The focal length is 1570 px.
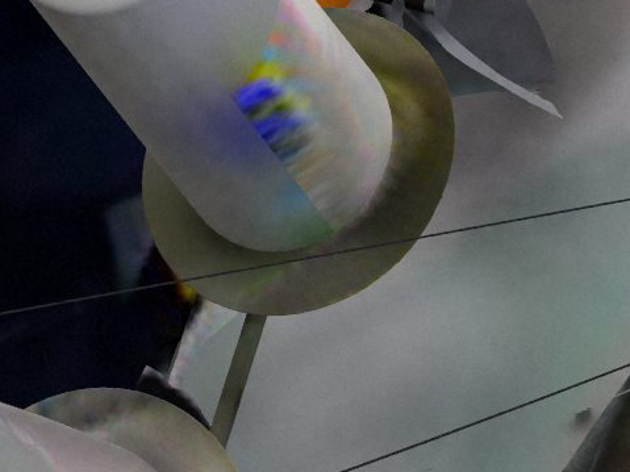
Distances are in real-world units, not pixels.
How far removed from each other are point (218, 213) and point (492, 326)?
0.244 m

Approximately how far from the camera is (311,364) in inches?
31.69

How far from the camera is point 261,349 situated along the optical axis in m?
0.818

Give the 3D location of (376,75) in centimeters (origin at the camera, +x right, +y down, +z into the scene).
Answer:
(2.5, -6.3, 62.2)

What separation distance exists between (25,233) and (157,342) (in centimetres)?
8.9

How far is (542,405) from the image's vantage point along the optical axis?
2.486 feet

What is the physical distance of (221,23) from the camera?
1.532 ft

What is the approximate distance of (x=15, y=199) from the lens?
847mm

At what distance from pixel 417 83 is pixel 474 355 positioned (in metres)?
0.205

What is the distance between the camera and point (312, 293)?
1.958ft

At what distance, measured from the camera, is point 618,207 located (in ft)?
2.553

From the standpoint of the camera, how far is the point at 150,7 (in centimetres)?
44.6

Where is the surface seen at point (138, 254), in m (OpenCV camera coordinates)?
(-0.095, 0.010, 0.868)

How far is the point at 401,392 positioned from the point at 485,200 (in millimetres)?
108

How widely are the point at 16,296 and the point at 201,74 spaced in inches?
15.01

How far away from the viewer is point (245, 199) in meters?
0.555

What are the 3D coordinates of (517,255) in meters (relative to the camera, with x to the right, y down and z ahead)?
(0.102, 0.010, 0.787)
